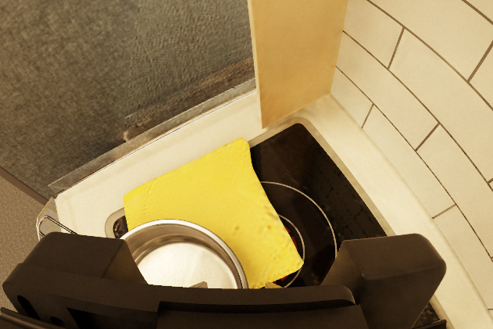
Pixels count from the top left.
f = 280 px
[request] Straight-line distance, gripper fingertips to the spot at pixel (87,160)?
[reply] The gap is 361 mm.
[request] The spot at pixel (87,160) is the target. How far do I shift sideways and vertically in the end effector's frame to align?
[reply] Move the gripper 239 mm to the left and 44 mm down.
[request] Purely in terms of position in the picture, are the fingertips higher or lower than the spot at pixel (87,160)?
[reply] In the picture, the fingertips appear lower than the spot at pixel (87,160).
